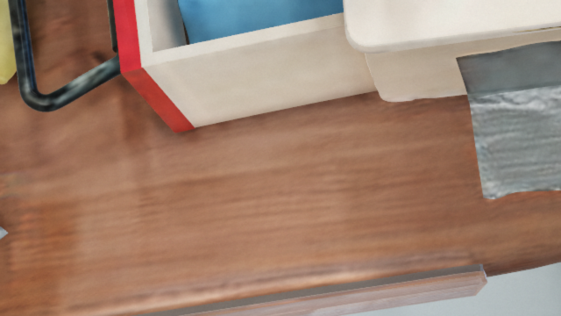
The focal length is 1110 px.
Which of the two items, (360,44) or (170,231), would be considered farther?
(170,231)

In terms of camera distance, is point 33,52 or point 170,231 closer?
point 170,231

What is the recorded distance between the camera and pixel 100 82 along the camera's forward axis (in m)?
0.494

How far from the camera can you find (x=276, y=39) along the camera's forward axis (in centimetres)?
44.0

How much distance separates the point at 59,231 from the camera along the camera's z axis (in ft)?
1.729

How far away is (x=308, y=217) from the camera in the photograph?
0.508 m

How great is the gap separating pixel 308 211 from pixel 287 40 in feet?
0.319

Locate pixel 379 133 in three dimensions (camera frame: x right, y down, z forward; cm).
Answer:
(4.5, -1.1, 51.3)

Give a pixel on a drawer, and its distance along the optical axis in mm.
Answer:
(198,91), 483 mm

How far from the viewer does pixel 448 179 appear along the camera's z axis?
1.647 ft

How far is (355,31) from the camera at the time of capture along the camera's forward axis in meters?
0.419

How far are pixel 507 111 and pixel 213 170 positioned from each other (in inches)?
5.42

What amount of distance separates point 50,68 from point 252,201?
12.4 centimetres

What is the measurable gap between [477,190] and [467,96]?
44mm

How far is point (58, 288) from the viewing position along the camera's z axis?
52.0 centimetres

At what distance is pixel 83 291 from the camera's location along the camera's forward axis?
0.518 meters

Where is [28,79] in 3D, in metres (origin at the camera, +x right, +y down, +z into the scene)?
(-0.113, -0.035, 0.499)

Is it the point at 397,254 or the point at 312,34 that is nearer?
the point at 312,34
